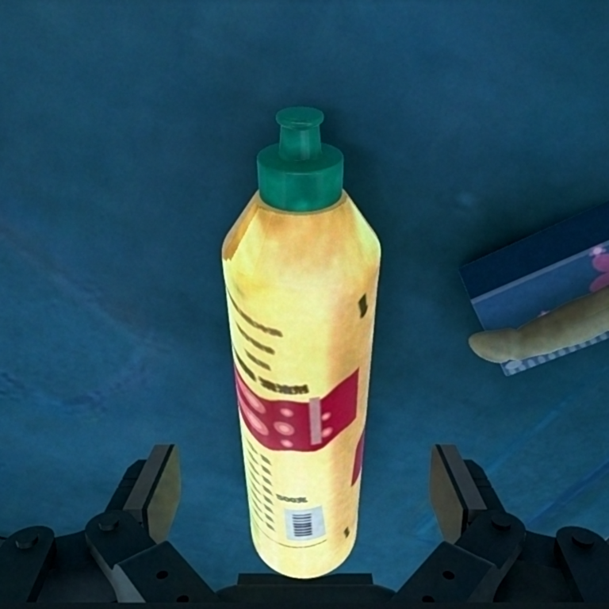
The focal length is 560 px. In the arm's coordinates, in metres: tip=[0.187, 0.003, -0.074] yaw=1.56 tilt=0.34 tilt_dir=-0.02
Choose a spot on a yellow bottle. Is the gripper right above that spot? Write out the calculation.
Yellow bottle: pixel (324, 336)
Where the gripper would land: (304, 407)
Error right in the image: about 0.007 m
Error up in the image: about 0.034 m
Image right, in the arm's axes = (cos(yaw), sin(yaw)) = (cos(1.56), sin(1.56)) = (0.011, 1.000)
Image up, in the arm's axes = (-sin(yaw), cos(yaw)) = (-1.000, 0.011)
Move = error right * image right + error up * image up = 0.007 * (0.011, 1.000) + 0.034 * (-1.000, 0.011) = (-0.034, 0.007) m
Goal = tip + move = (0.187, 0.003) + (-0.034, 0.007) = (0.153, 0.010) m
Distance to move = sqrt((-0.034)^2 + 0.007^2) = 0.035 m
Lined up (within 0.02 m)? 0.035 >= 0.02, so no
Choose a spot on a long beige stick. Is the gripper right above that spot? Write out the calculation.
Long beige stick: pixel (556, 330)
Where the gripper would land: (304, 407)
Error right in the image: about 0.100 m
Error up in the image: about 0.019 m
Image right, in the arm's axes = (cos(yaw), sin(yaw)) = (cos(1.56), sin(1.56)) = (0.011, 1.000)
Image up, in the arm's axes = (-sin(yaw), cos(yaw)) = (-1.000, 0.011)
Move = error right * image right + error up * image up = 0.100 * (0.011, 1.000) + 0.019 * (-1.000, 0.011) = (-0.018, 0.100) m
Goal = tip + move = (0.187, 0.003) + (-0.018, 0.100) = (0.169, 0.103) m
Distance to move = sqrt((-0.018)^2 + 0.100^2) = 0.102 m
Lined up (within 0.02 m)? 0.102 >= 0.02, so no
